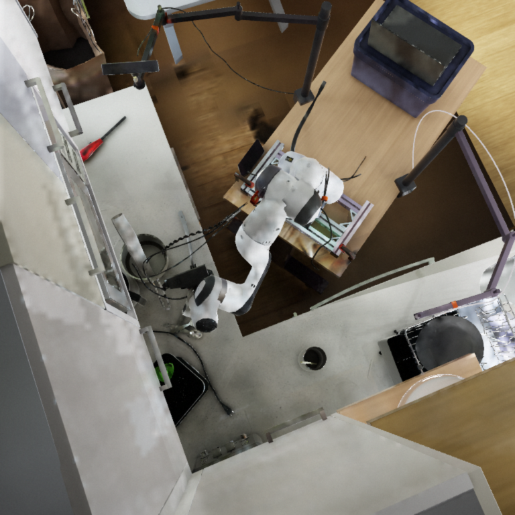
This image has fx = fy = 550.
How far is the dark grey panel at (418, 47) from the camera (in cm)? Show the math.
True size ≈ 31.9 cm
Edges: (382, 24), (447, 66)
Size in the image = √((447 − 382)² + (66 − 24)²) = 77 px
Distance = focal length × true size / size in the image = 550 × 31.9 / 77 = 227.9 cm
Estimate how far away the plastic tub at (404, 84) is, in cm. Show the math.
True size ≈ 41.7 cm
Edges: (365, 27), (449, 84)
Size in the image = √((449 − 365)² + (84 − 27)²) = 102 px
Distance = focal length × true size / size in the image = 550 × 41.7 / 102 = 224.9 cm
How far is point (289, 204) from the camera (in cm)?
162.7
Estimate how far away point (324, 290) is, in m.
3.031
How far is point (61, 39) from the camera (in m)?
2.665
